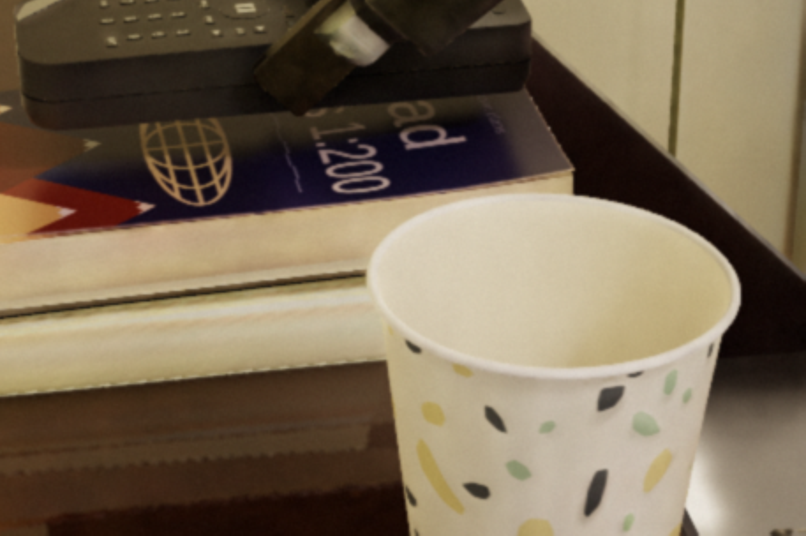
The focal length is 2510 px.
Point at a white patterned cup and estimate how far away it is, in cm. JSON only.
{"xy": [538, 341], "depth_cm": 65.7}
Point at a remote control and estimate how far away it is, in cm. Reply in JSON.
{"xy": [80, 44], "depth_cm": 77.0}
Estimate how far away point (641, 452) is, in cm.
58.8
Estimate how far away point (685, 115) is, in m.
1.705
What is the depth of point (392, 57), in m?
0.771
